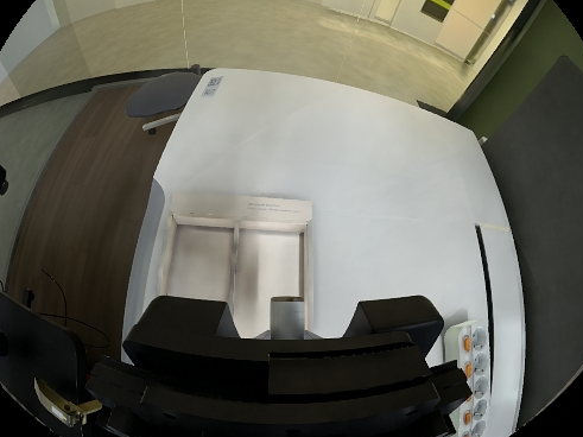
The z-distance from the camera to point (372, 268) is 30.4 cm.
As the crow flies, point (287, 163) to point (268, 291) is 19.4 cm.
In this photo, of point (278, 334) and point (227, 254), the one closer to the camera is point (278, 334).
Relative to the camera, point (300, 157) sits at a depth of 36.3 cm.
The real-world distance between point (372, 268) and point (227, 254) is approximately 19.5 cm.
